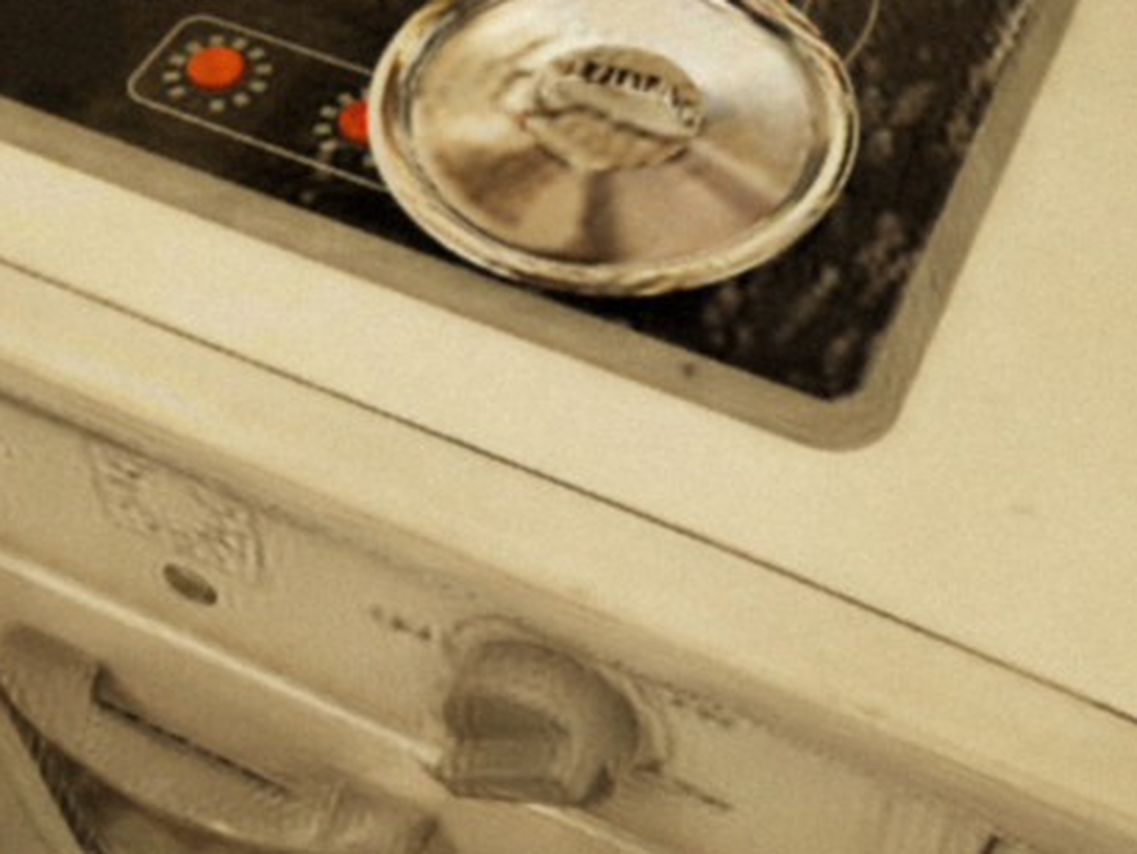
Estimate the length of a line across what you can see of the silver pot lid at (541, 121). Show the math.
Actual size ≈ 9.9 cm
Edge pixels: (367, 121), (858, 121)
Apparent size = 858 - 367 = 491 px
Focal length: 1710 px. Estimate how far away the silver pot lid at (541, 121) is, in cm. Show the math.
Depth = focal length × actual size / apparent size = 1710 × 9.9 / 491 = 34.5 cm
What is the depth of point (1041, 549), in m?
0.29
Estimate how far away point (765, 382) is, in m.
0.31
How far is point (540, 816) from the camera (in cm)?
38.2
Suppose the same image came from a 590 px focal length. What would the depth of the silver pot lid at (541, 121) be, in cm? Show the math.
Depth = focal length × actual size / apparent size = 590 × 9.9 / 491 = 11.9 cm
